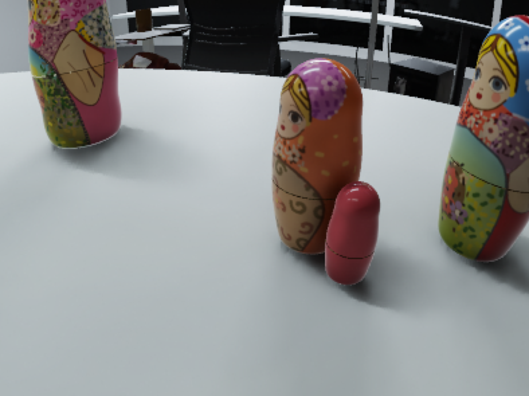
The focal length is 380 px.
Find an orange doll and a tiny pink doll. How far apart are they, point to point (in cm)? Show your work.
Orange doll: pixel (332, 124), depth ~ 14.5 cm
Tiny pink doll: pixel (336, 271), depth ~ 16.4 cm
Difference across the image ~ 6.1 cm
Depth difference = 16.4 - 14.5 = 1.9 cm
Total distance = sqrt(difference across the image**2 + depth difference**2) = sqrt(6.1**2 + 1.9**2) = 6.4 cm
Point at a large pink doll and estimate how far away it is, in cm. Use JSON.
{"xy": [87, 102], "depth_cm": 27.8}
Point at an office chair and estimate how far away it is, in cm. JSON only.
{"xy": [247, 40], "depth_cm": 144.6}
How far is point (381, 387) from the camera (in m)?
0.123
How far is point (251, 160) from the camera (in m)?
0.274
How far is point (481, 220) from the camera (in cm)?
16.2
